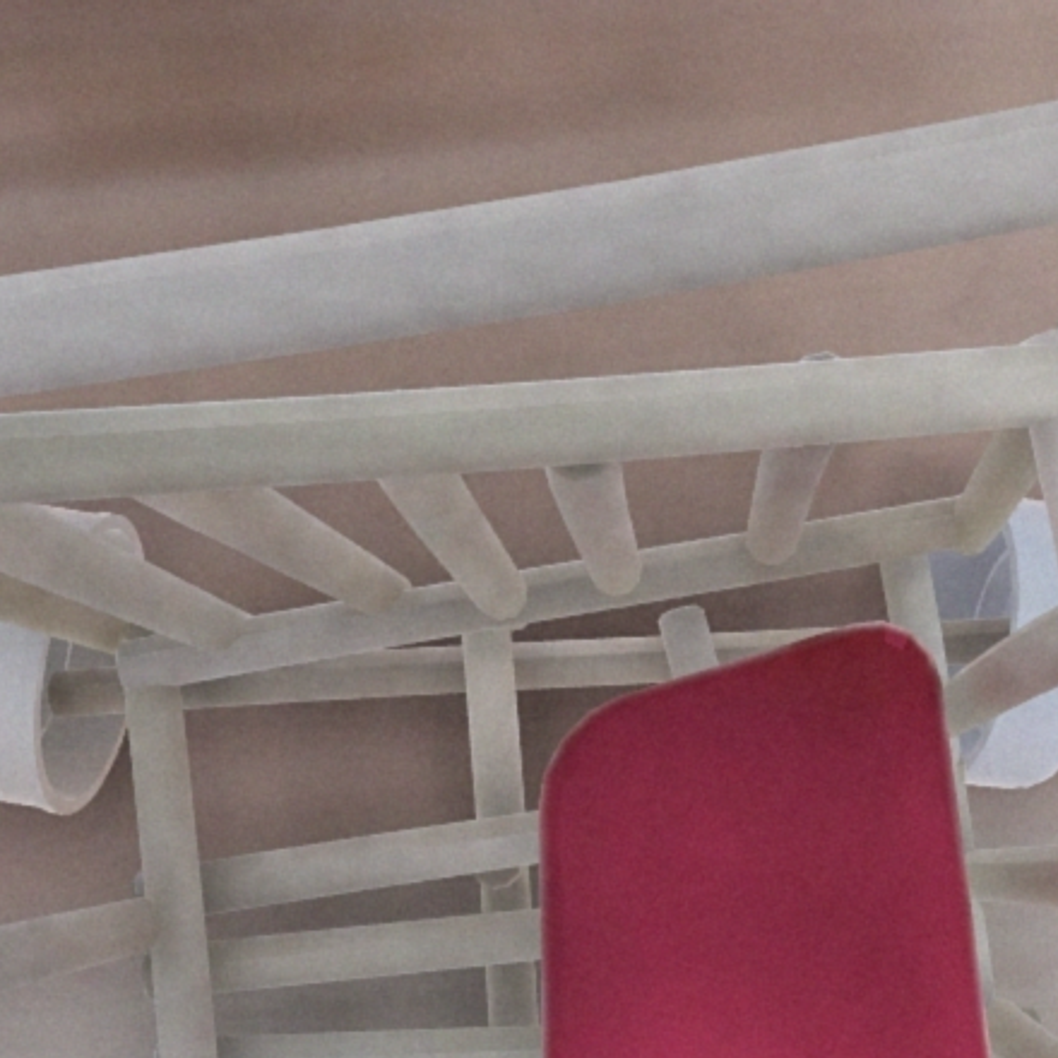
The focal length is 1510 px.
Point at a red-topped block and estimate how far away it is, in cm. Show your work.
Pixel: (679, 953)
Endpoints: (541, 1009), (982, 1002)
Span in pixels = √((982 − 541)² + (1009 − 1002)²) = 441 px
True span ≈ 3.0 cm
Depth = focal length × true span ÷ span in pixels = 1510 × 3.0 ÷ 441 = 10.3 cm
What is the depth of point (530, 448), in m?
0.08
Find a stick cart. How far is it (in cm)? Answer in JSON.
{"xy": [1015, 602], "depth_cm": 14.8}
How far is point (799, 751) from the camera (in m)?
0.10
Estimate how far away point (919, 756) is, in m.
0.10
